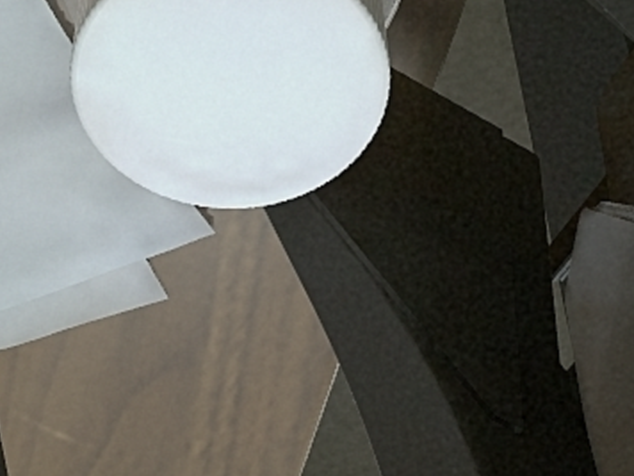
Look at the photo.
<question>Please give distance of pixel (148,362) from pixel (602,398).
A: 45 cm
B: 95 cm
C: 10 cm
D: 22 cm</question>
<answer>D</answer>
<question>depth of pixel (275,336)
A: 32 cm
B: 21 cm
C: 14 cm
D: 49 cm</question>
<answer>A</answer>
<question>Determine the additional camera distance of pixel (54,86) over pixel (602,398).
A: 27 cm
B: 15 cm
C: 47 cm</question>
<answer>B</answer>
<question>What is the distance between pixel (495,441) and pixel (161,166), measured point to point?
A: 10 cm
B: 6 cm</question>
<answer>B</answer>
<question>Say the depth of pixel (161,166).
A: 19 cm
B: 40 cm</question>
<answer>A</answer>
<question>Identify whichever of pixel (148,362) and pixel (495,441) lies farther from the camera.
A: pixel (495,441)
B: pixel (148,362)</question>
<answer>B</answer>
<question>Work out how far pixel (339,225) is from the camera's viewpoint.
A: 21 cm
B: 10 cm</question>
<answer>A</answer>
